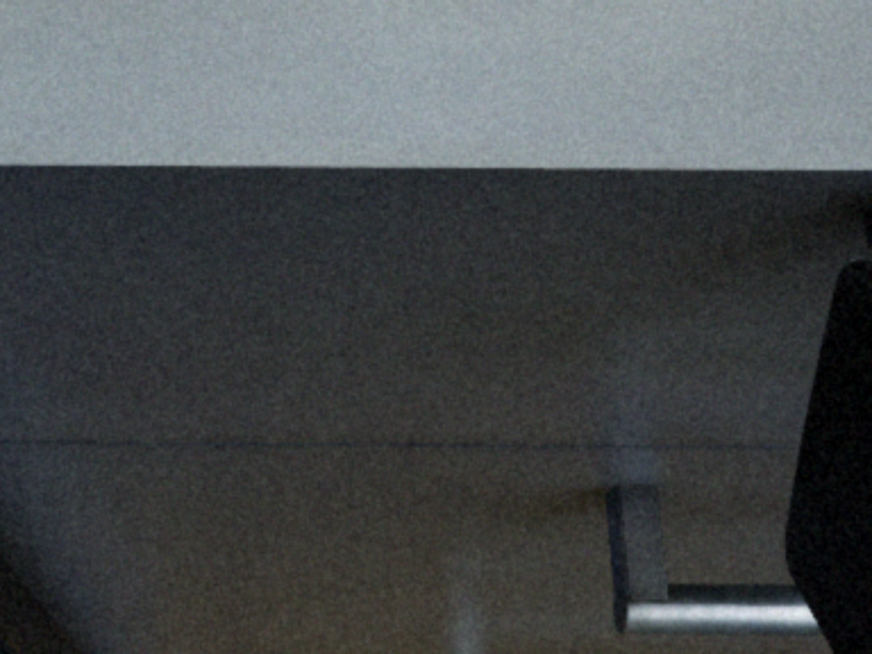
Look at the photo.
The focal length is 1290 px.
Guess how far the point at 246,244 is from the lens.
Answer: about 20.6 centimetres
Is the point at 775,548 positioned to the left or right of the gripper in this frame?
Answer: right
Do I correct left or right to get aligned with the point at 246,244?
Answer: left
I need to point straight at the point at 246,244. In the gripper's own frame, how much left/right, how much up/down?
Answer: left: 1.1 centimetres and down: 4.1 centimetres
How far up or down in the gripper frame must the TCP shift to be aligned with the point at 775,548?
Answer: down: 20.0 centimetres
